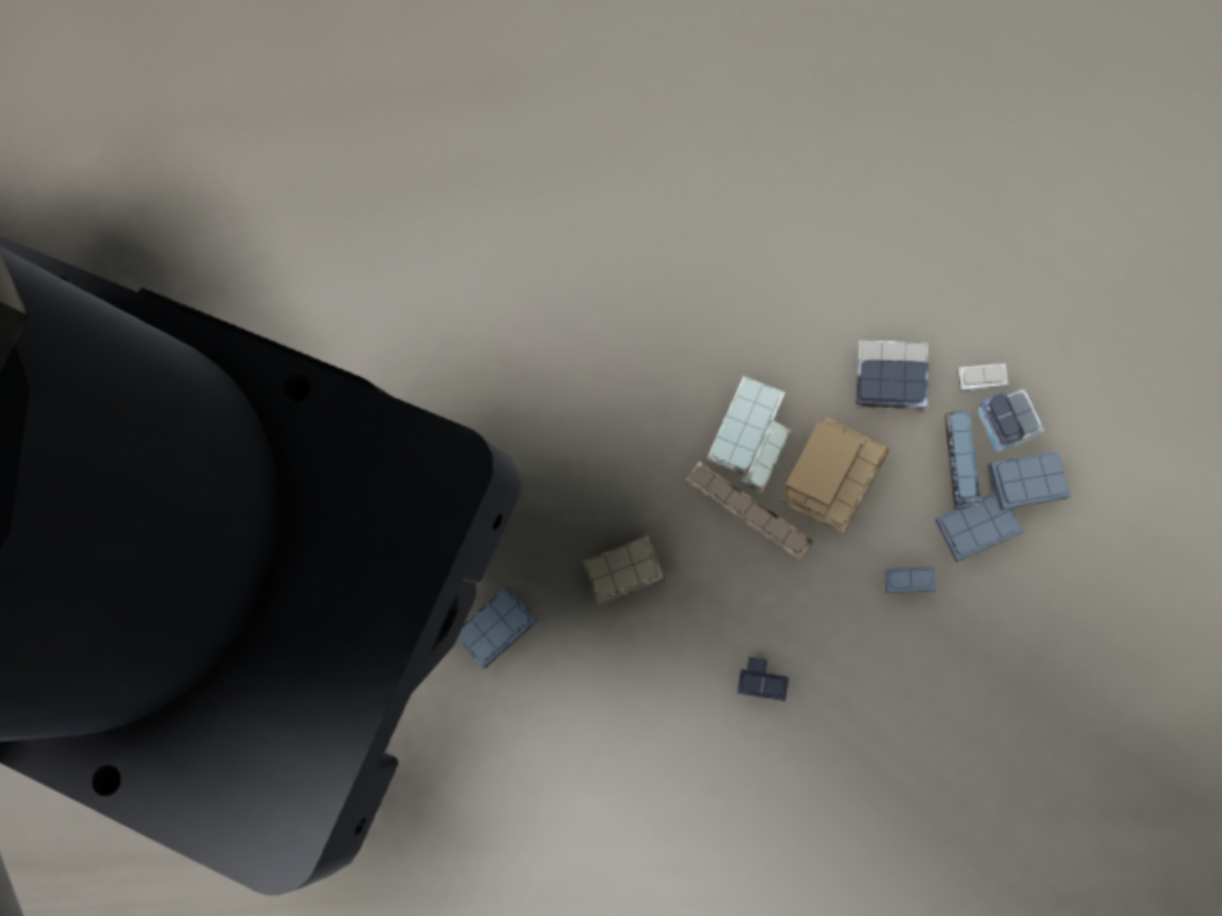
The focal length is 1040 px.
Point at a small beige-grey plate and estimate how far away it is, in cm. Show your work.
Position in the image: (624, 574)
Endpoints: (590, 583), (657, 557)
Apparent size = √((657 - 590)² + (583 - 557)²) = 72 px
Physical size ≈ 2.4 cm
Distance from the camera = focal length · physical size / apparent size = 1040 · 2.4 / 72 = 34.7 cm
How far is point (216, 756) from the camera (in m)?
0.136
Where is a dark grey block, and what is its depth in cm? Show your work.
Position in the image: (871, 375)
Endpoints: (856, 382), (928, 385)
Apparent size = √((928 - 856)² + (385 - 382)²) = 72 px
Physical size ≈ 2.4 cm
Distance from the camera = focal length · physical size / apparent size = 1040 · 2.4 / 72 = 34.7 cm
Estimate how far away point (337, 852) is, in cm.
13.7
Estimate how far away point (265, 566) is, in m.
0.139
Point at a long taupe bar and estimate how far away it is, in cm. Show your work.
Position in the image: (731, 495)
Endpoints: (692, 470), (806, 550)
Apparent size = √((806 - 692)² + (550 - 470)²) = 139 px
Physical size ≈ 4.7 cm
Distance from the camera = focal length · physical size / apparent size = 1040 · 4.7 / 139 = 35.2 cm
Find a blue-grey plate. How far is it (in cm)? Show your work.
Position in the image: (498, 621)
Endpoints: (468, 651), (523, 602)
Apparent size = √((523 - 468)² + (651 - 602)²) = 74 px
Physical size ≈ 2.4 cm
Distance from the camera = focal length · physical size / apparent size = 1040 · 2.4 / 74 = 33.7 cm
